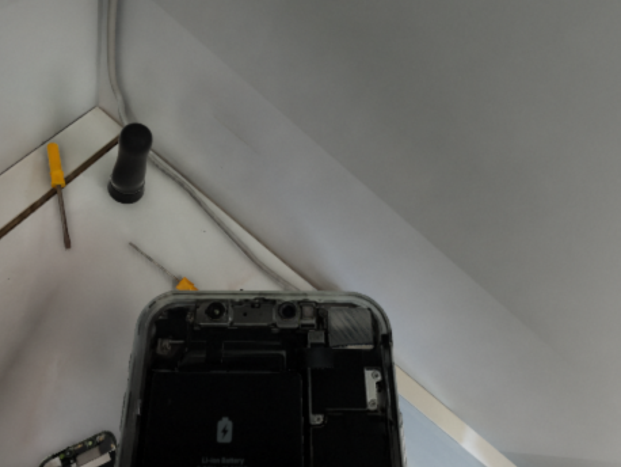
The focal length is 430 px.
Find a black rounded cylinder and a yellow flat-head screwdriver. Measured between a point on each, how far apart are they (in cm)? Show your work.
Black rounded cylinder: at (129, 177), depth ≈ 49.3 cm
Yellow flat-head screwdriver: at (53, 160), depth ≈ 52.4 cm
Difference across the image ≈ 10.5 cm
Depth difference = 52.4 - 49.3 = 3.1 cm
Straight-line distance = √(difference across the image² + depth difference²) = √(10.5² + 3.1²) = 10.9 cm
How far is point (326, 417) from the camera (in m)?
0.119
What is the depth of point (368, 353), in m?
0.128
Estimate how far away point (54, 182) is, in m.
0.516
